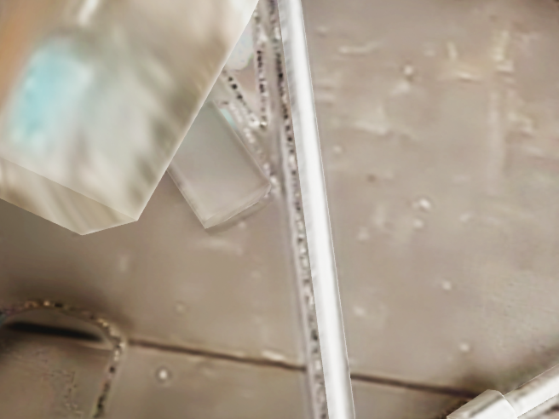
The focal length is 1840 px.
Which of the point at (478, 403) and the point at (70, 209) is at the greater distance from the camera? the point at (478, 403)
How far is the socket bar @ (499, 415) from where the picture was taken? 48.2 centimetres
What distance is the point at (507, 404) from the camera at? 48.3 centimetres
what's the real distance the socket bar @ (499, 415) to the point at (322, 265) 6.5 centimetres
In this picture, how far from the camera is the point at (40, 142)? 26.5 centimetres
Please compute the straight-line distance between the point at (511, 416) and the point at (70, 209). 23.5 centimetres
Of the point at (68, 181) and the point at (511, 416), which has the smaller depth? the point at (68, 181)
